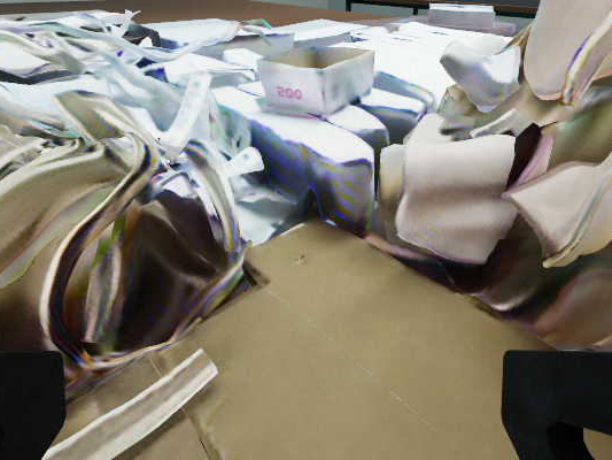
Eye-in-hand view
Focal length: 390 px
Question: Estimate how far from the lens the folded off-white sheet at (x=471, y=174) is.
A. 14 cm
B. 61 cm
C. 6 cm
D. 29 cm
Answer: D. 29 cm

Question: Work out how far the small open box at (x=287, y=82) is from the camera's viewpoint.
A. 21 cm
B. 88 cm
C. 179 cm
D. 43 cm
Answer: D. 43 cm

Question: From this vantage point, how far off is point (x=12, y=124)?
A. 32 cm
B. 53 cm
Answer: A. 32 cm

